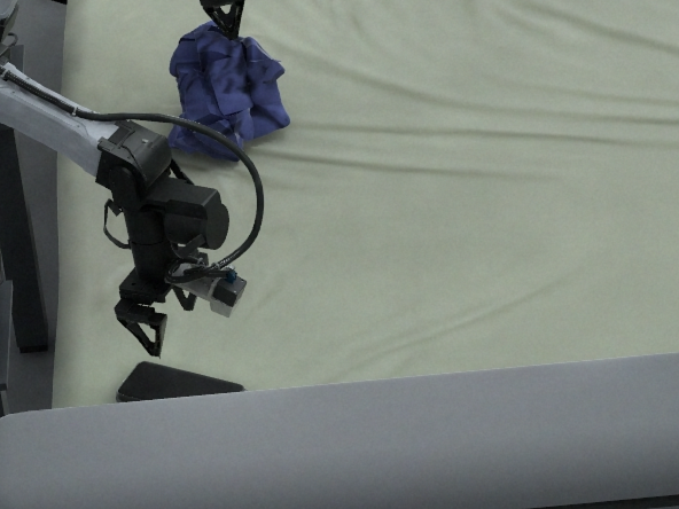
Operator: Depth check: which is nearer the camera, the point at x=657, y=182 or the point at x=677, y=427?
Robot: That would be the point at x=677, y=427.
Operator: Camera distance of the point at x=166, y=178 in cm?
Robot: The depth is 294 cm.
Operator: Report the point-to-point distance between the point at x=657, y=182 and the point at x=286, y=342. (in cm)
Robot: Somewhere around 62 cm.
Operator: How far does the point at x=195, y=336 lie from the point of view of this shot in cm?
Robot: 324 cm from the camera.
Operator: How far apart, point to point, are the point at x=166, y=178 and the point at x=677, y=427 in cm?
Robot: Roughly 89 cm in a straight line.
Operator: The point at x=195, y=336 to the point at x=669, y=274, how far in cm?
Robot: Somewhere around 65 cm.
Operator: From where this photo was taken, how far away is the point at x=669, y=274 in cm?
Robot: 330 cm, roughly.
